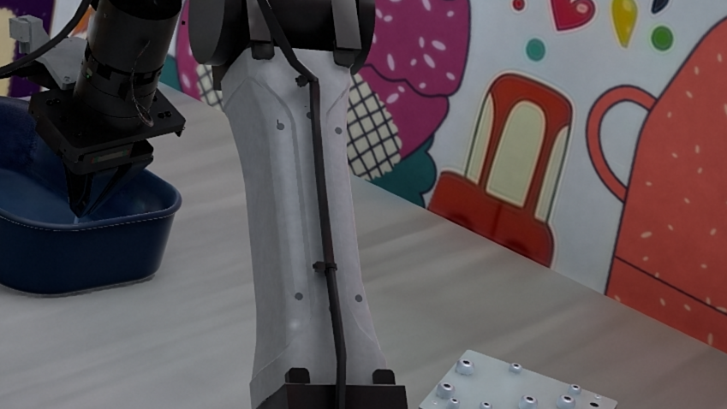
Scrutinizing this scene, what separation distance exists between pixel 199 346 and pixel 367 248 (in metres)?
0.28

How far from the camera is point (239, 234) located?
156.1cm

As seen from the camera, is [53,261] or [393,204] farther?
[393,204]

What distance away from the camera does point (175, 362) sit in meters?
1.32

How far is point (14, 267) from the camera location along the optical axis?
4.456ft

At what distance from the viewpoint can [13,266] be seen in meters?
1.36

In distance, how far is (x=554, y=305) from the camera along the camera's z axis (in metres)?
1.56

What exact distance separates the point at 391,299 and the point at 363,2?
0.48 meters

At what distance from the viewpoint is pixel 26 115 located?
156.8 centimetres

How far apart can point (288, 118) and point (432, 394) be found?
1.057ft

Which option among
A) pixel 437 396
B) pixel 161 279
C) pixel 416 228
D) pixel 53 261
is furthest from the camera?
pixel 416 228

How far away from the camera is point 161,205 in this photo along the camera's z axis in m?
1.47

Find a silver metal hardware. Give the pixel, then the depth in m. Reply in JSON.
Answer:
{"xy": [486, 404], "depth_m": 1.267}

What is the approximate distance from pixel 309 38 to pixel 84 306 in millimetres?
405

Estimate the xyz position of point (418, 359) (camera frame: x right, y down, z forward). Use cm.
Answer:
(4.1, 11.6, 140.9)

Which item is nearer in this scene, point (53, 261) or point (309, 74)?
point (309, 74)

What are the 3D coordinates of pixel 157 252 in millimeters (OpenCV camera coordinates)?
(-157, 37, 1427)

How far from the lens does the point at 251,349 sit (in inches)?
53.74
